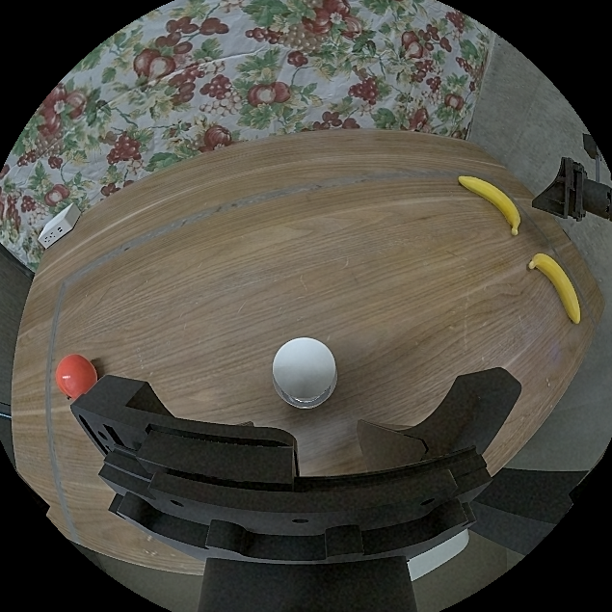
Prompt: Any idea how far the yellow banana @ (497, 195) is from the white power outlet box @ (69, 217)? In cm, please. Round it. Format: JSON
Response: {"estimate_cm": 100}

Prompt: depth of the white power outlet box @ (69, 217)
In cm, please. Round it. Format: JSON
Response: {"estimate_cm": 33}

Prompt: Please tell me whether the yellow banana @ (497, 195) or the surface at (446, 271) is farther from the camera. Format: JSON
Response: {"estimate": "yellow banana @ (497, 195)"}

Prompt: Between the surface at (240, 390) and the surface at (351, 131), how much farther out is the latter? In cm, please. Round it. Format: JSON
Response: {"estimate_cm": 27}

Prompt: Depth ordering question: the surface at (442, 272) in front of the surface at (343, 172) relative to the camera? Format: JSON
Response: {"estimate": true}

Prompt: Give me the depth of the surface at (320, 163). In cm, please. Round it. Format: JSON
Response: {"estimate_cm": 38}

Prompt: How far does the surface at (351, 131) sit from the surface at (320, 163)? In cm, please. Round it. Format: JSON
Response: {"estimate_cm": 22}

